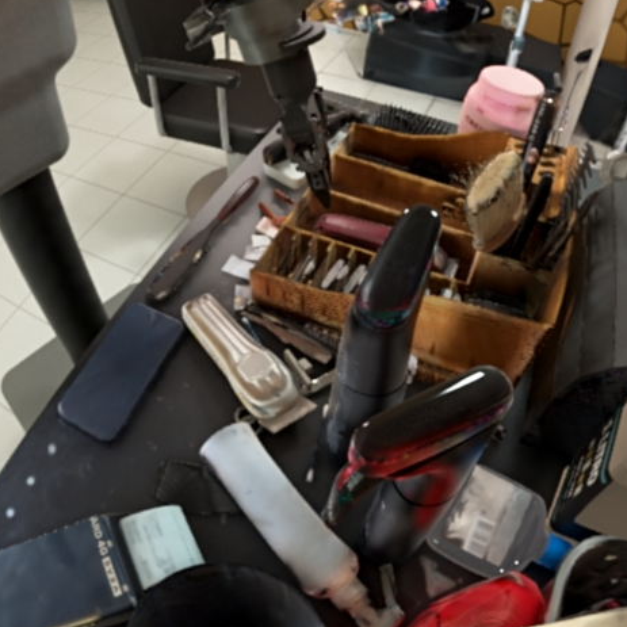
- The dark blue box @ [75, 591] and the silver hair clipper @ [278, 394]: which of them is farther from the lens?
= silver hair clipper
- distance the dark blue box @ [75, 591] and pixel [382, 375]
Answer in inches. Roughly is fine. Leave out the unit.
= 12
- how about the white squeeze tube @ [308, 555], is it farther than 22 inches from the camera
= no
- What is the depth value of pixel [58, 218], in inches? Roughly is fine. Leave out the unit.
= 33
- dist the white squeeze tube @ [308, 555] to the silver hair clipper @ [278, 394], in inches? Roughly is fine. Leave out the unit.
= 6
- From the camera's point of view, is pixel [182, 6] more than 120 inches away?
= no
- In this picture, how far from the camera is pixel [382, 375], in inches? Roughly is fine. Leave out the unit.
= 13
- Is pixel [507, 268] further away from the camera than pixel [58, 318]?
= no
